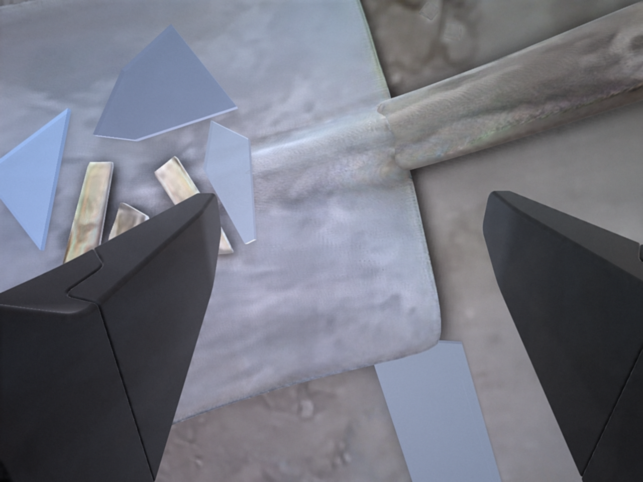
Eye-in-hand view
1. Give me the depth of the small yellowish strip seen at (93, 197). Tell me briefly.
Looks like 252 millimetres.
2. Let me know the depth of the triangular shard seen at (29, 171). Tell me briefly.
About 253 millimetres.
3. From this vantage point, how far off is the spot at (607, 53)? Answer in a sentence.
It's roughly 207 millimetres from the lens.
4. What distance separates the pointed flat shard seen at (221, 165) from the camera? Tell me briefly.
Roughly 247 millimetres from the viewpoint.
5. I'd like the distance from the camera to the spot at (269, 407). Tell me briefly.
Around 306 millimetres.
6. More than 400 millimetres between the camera and the spot at (337, 286)?
No.
7. Who's closer to the camera, the spot at (626, 370) or the spot at (301, 376)? Answer in a sentence.
The spot at (626, 370) sits closer.
